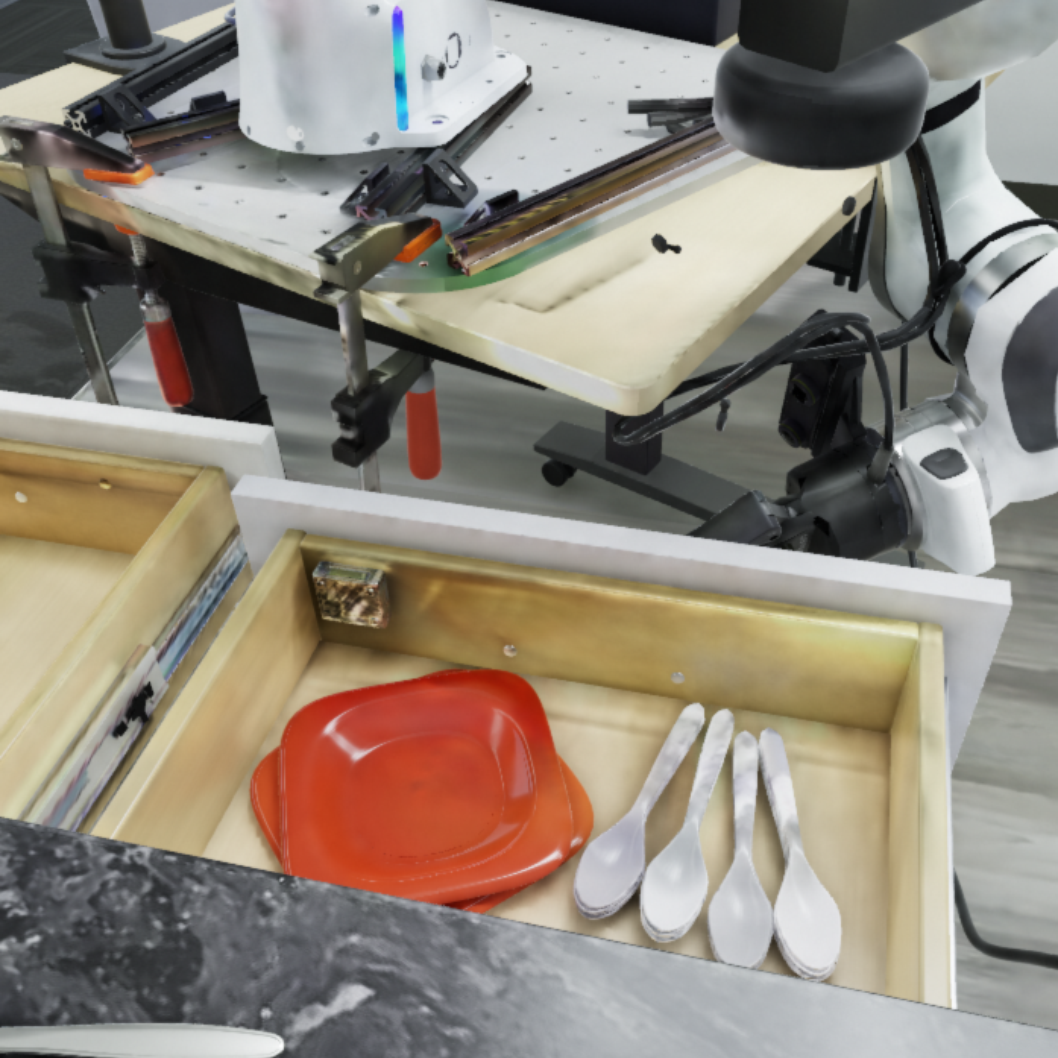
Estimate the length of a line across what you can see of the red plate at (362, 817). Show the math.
Physical size ≈ 15.0 cm
Edges: (279, 816), (561, 769)
Size in the image = sqrt((561 - 279)^2 + (816 - 769)^2) = 286 px
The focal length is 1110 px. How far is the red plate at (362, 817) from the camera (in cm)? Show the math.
Depth = focal length * physical size / size in the image = 1110 * 15.0 / 286 = 58.2 cm
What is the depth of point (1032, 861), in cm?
139.6
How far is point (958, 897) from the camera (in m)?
0.83
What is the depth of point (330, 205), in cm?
74.7
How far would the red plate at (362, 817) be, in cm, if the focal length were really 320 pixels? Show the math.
Depth = focal length * physical size / size in the image = 320 * 15.0 / 286 = 16.8 cm
